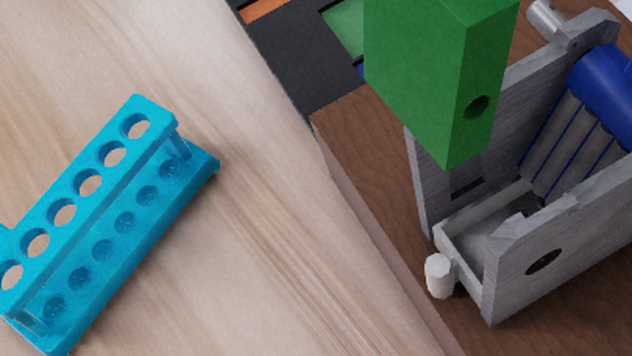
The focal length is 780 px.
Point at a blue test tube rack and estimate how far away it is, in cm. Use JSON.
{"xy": [89, 266], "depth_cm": 49.5}
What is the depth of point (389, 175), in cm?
41.7
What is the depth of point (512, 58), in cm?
43.9
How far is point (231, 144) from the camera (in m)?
0.538
